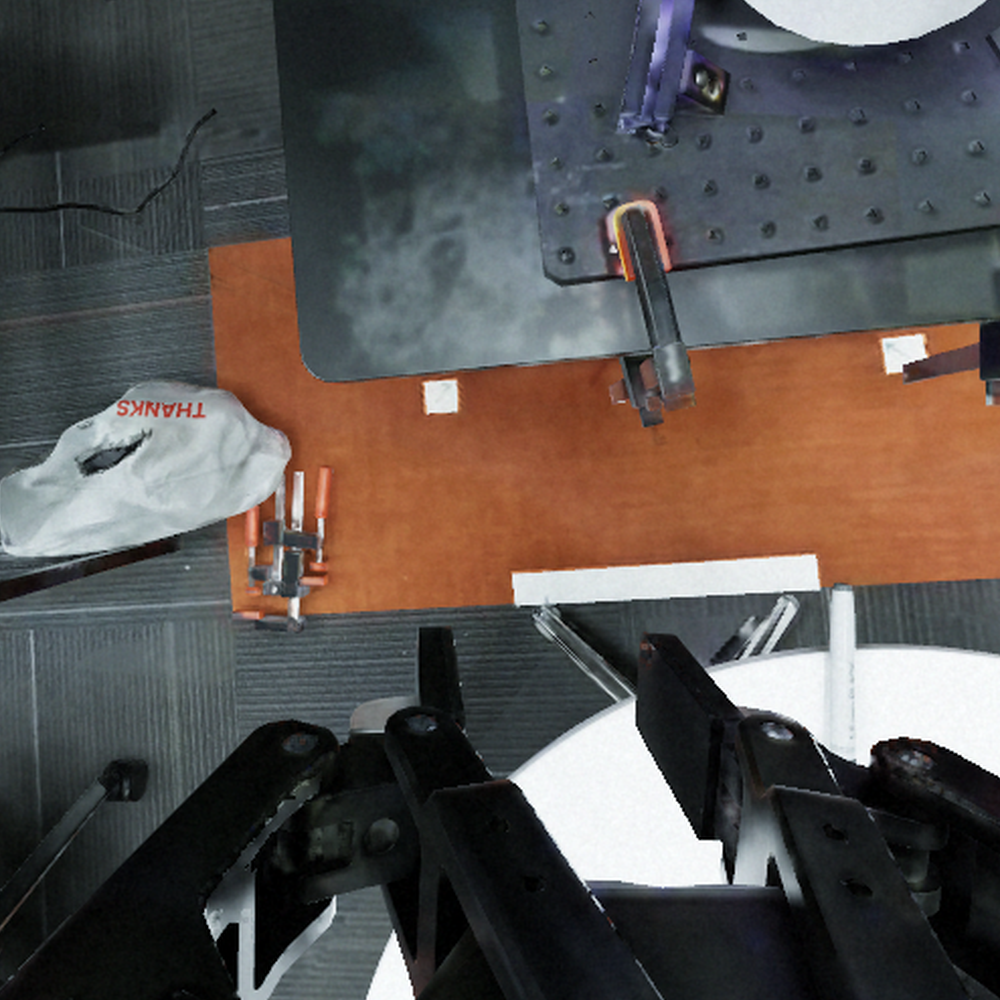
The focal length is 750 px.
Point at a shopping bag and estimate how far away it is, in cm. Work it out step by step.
Pixel: (183, 476)
Edges: (119, 400), (157, 538)
Apparent size = sqrt((157 - 119)^2 + (538 - 400)^2) = 143 px
Physical size: about 20.7 cm
Distance from the camera = focal length * physical size / apparent size = 750 * 20.7 / 143 = 108.6 cm
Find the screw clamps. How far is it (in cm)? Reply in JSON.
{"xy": [290, 579], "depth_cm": 112.7}
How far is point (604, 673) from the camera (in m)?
1.055
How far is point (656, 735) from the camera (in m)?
0.148
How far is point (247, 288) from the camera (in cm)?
123.4
